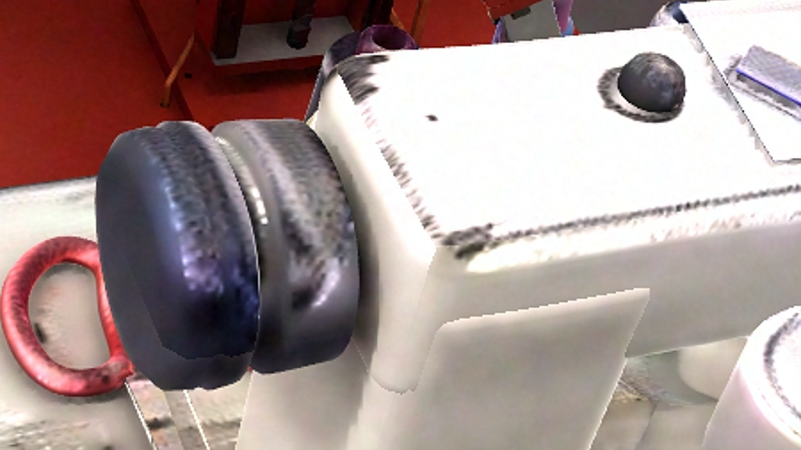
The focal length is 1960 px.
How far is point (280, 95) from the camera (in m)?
1.496
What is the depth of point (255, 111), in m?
1.477
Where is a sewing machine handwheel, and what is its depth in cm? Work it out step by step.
Position in the image: (226, 212)
Opposite edges: (207, 129), (247, 368)
Apparent size = sqrt((247 - 207)^2 + (368 - 129)^2) = 242 px
Actual size ≈ 7.1 cm
Depth = focal length * actual size / apparent size = 1960 * 7.1 / 242 = 57.5 cm
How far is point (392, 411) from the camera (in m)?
0.610
